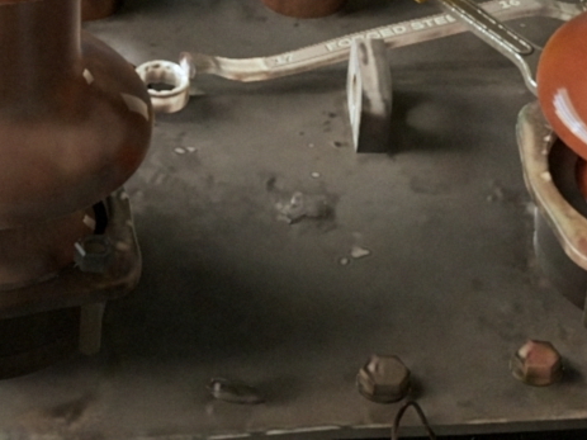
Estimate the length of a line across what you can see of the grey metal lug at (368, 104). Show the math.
Physical size ≈ 5.6 cm
Edges: (368, 38), (368, 153)
Size in the image = 153 − 38 = 115 px
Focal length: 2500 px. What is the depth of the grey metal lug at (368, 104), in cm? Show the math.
Distance = focal length × physical size / size in the image = 2500 × 5.6 / 115 = 121.7 cm
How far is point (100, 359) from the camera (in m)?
1.039
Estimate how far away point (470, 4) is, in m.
1.150
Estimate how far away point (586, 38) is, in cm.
107.5
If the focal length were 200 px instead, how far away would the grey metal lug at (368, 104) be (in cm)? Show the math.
Distance = focal length × physical size / size in the image = 200 × 5.6 / 115 = 9.7 cm
